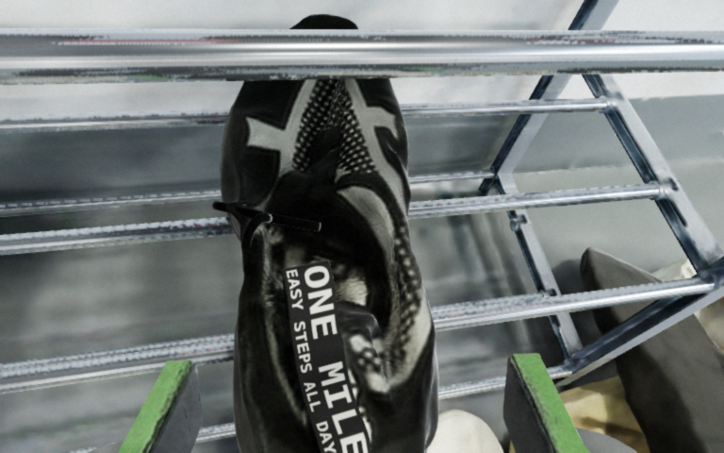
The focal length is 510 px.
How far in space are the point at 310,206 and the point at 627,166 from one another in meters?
0.514

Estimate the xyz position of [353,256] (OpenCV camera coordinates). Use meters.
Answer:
(-0.003, 0.013, 0.215)

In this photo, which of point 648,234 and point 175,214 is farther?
point 648,234

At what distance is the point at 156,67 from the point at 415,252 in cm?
42.2

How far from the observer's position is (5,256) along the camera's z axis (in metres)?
0.436

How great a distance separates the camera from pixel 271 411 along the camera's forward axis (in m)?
0.179

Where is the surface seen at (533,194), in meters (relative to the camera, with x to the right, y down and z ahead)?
(0.098, -0.018, 0.293)

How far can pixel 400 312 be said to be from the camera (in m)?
0.200

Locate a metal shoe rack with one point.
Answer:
(144,46)

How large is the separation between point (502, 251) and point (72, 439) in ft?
1.321

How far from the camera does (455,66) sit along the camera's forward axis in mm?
102

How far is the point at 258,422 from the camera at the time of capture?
178 millimetres

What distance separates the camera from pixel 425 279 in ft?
1.587

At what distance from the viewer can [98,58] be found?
8.6cm

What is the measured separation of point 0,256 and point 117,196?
113 mm

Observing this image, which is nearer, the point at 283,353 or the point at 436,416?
the point at 283,353

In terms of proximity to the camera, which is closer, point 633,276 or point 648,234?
point 633,276

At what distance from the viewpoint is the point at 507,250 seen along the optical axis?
20.30 inches
